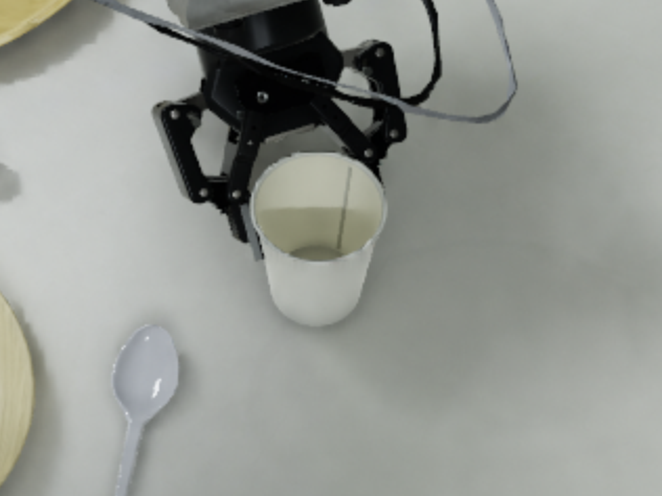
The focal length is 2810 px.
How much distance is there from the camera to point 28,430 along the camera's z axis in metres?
1.588

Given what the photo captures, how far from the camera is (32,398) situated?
62.97 inches

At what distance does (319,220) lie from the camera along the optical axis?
1.657m

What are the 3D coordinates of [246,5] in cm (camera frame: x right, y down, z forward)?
(-4.5, -12.9, 150.0)

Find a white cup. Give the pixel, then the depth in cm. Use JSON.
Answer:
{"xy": [311, 237], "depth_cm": 166.9}

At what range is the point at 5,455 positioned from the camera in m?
1.583

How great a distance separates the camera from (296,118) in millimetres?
1609

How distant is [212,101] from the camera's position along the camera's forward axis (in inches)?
62.80

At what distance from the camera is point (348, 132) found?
5.299 feet

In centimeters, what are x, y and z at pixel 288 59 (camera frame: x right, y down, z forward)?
(-2.4, -10.7, 160.3)

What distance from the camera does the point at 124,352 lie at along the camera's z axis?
162.5 centimetres

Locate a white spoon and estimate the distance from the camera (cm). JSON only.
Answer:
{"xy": [147, 346], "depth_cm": 163.0}
